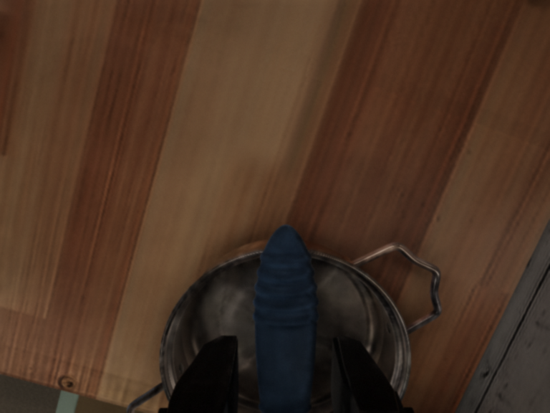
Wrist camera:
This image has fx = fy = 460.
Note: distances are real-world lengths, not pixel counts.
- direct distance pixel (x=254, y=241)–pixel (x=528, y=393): 12.3 cm
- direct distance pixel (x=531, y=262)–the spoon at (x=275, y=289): 12.2 cm
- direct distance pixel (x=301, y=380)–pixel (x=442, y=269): 8.4 cm
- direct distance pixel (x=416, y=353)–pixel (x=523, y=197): 8.4 cm
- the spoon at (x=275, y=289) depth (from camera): 15.7 cm
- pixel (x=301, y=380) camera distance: 16.3 cm
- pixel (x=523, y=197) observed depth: 19.8 cm
